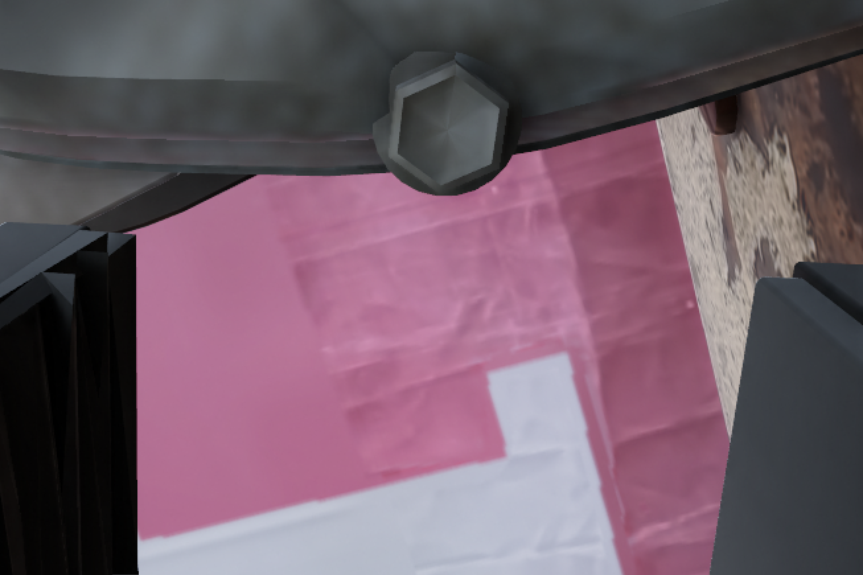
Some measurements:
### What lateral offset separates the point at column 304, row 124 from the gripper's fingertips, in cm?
1.3 left

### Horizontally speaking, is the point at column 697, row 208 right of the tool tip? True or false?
True.

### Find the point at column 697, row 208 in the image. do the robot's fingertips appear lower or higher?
Lower.

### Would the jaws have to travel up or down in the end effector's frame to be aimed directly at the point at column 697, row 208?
down

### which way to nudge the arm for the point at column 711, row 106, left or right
right

